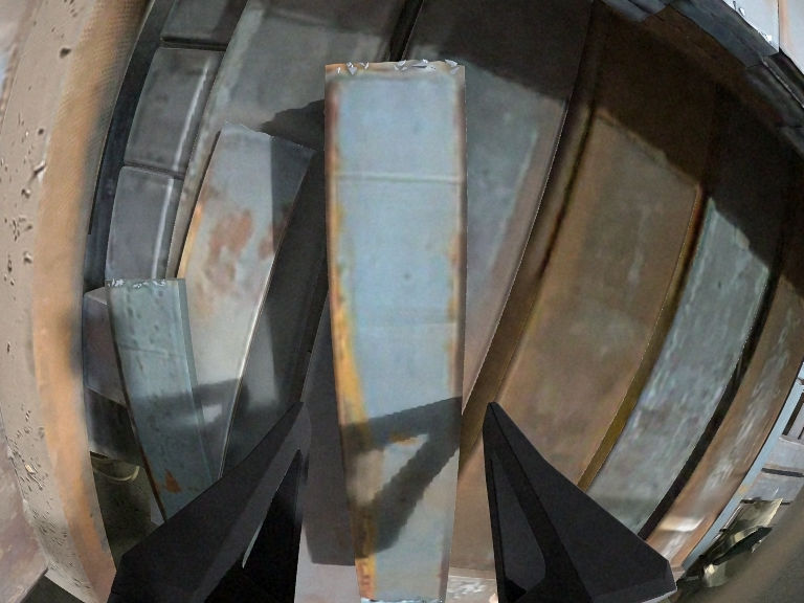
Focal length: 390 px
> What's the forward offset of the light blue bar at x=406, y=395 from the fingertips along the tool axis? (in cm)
Around 0.7 cm forward.
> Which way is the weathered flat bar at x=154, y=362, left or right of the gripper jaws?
That's left.
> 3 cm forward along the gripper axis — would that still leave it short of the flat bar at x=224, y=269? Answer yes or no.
Yes.
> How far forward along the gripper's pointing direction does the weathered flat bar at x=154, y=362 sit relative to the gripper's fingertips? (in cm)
2.6 cm from the fingertips.
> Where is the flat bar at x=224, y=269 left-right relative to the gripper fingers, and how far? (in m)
It comes to 0.069 m left.
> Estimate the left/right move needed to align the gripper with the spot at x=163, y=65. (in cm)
I'd say 13.1 cm left.
